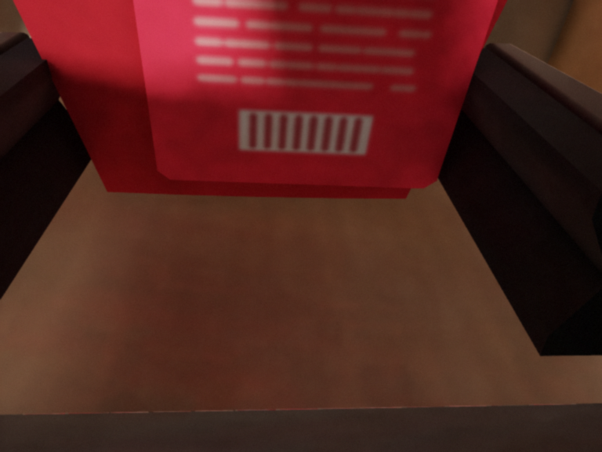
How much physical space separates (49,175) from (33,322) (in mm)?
29

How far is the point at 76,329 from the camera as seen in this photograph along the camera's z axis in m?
0.10

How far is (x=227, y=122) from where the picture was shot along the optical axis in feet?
0.29

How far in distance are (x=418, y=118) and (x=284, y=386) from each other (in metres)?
0.05

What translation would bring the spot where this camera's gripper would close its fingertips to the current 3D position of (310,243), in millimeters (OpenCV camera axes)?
(10, 31, 27)

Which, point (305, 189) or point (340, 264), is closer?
point (305, 189)

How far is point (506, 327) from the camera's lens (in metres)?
0.12

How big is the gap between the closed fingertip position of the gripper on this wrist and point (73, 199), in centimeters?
5.5

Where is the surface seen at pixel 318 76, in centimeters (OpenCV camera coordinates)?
(0.3, -2.3, 8.2)

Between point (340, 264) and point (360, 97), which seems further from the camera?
point (340, 264)

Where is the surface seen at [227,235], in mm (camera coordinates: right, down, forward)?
(-17, 2, 129)

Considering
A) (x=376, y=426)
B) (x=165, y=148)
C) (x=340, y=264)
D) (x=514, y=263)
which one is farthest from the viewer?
(x=340, y=264)

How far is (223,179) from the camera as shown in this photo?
0.315 ft

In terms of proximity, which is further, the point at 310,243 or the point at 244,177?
the point at 310,243

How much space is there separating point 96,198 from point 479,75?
91 millimetres

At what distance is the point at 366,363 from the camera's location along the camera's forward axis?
105 mm

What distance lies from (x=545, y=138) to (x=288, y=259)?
7.4 centimetres

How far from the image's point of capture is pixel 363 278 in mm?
126

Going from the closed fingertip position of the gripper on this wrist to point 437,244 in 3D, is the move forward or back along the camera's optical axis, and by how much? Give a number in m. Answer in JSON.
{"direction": "forward", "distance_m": 0.039}

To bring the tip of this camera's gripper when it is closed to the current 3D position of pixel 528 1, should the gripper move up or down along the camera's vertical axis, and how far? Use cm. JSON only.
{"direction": "up", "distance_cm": 4.3}

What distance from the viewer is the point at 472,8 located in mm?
75

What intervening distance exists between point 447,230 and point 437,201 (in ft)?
0.05

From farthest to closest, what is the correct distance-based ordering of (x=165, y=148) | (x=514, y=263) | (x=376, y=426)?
(x=165, y=148) > (x=514, y=263) > (x=376, y=426)

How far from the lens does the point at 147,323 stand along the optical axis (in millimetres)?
101

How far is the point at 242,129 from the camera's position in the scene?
89mm

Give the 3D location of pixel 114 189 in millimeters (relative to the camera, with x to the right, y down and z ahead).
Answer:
(-34, -7, 99)
